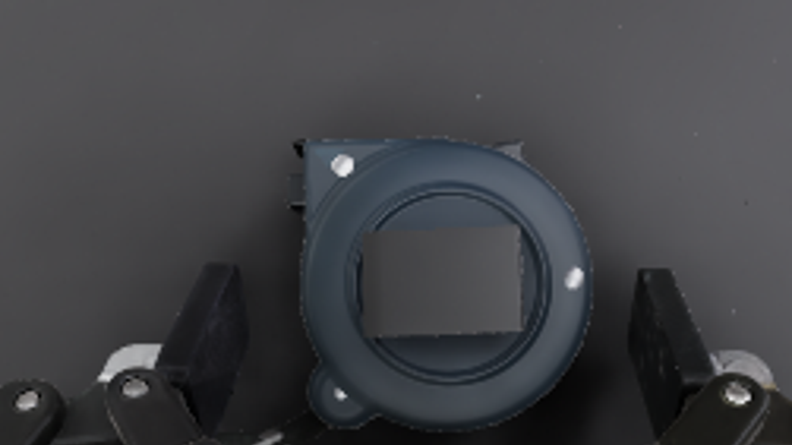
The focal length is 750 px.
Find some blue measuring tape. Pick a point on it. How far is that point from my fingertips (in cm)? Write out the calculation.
Where the fingertips would meet: pixel (435, 270), depth ≈ 17.0 cm
Blue measuring tape: pixel (487, 269), depth ≈ 14.1 cm
Forward = object depth - fingertip depth = 14.1 - 17.0 = -2.9 cm
Right of the fingertips ≈ 1.0 cm
Down from the fingertips ≈ -0.5 cm
Total distance = √(forward² + right² + down²) = √((-2.9)² + 1.0² + (-0.5)²) = 3.1 cm
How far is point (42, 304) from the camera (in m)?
0.174
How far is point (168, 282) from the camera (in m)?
0.176
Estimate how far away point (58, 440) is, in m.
0.105
